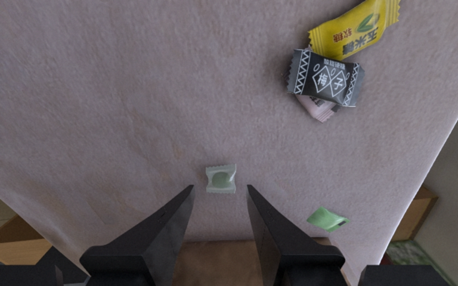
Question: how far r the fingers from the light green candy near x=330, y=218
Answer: 12.4 cm.

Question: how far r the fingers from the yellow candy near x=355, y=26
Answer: 13.9 cm.

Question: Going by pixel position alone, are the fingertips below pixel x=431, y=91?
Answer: Yes.

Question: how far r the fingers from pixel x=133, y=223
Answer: 12.5 cm.

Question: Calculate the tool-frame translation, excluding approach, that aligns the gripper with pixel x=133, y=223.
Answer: Left: 10.2 cm, then down: 7.1 cm.

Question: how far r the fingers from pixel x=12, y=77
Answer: 17.0 cm.

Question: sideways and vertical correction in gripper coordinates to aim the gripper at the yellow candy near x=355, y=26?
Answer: Right: 7.8 cm, then up: 11.5 cm.

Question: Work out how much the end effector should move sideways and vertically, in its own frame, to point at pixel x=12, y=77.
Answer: Left: 14.5 cm, then up: 8.7 cm.

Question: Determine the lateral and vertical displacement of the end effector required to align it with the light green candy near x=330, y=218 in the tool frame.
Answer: Right: 11.3 cm, then down: 5.1 cm.

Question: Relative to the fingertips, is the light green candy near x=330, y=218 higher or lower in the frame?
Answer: Lower.

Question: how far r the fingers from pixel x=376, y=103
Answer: 13.2 cm.

